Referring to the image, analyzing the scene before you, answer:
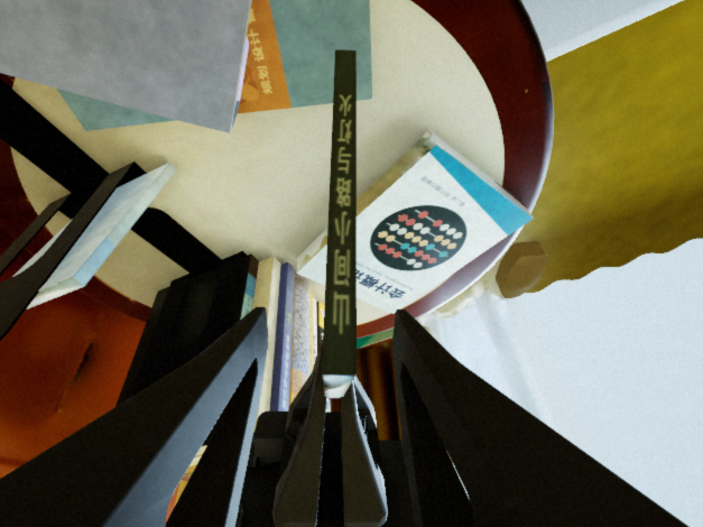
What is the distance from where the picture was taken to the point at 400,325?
104 millimetres

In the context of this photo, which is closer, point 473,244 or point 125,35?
point 125,35

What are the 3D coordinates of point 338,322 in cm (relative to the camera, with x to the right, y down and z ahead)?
(-0.4, 1.4, 10.1)

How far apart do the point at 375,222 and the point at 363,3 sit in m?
0.21

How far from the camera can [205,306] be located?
1.416 feet

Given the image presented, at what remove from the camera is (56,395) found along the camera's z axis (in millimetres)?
458

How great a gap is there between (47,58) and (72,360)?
0.42 metres

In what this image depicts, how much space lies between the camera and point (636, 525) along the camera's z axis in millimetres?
44

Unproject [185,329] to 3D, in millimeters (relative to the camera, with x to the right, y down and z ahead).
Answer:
(-192, 69, 425)

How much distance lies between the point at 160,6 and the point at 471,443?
24.0cm

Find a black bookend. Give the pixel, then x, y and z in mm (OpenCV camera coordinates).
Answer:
(157, 232), at (-225, -41, 413)

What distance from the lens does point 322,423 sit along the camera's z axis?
17.6cm

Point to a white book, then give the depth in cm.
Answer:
(410,221), 39.7 cm

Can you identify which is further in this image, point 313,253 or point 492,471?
point 313,253

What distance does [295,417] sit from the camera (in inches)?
8.55

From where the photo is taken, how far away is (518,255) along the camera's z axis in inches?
48.25

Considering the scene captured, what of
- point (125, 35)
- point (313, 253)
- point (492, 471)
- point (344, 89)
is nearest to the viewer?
point (492, 471)

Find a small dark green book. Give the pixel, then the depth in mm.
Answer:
(345, 275), 106 mm

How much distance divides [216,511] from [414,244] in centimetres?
36.7

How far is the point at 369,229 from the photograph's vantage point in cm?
40.2
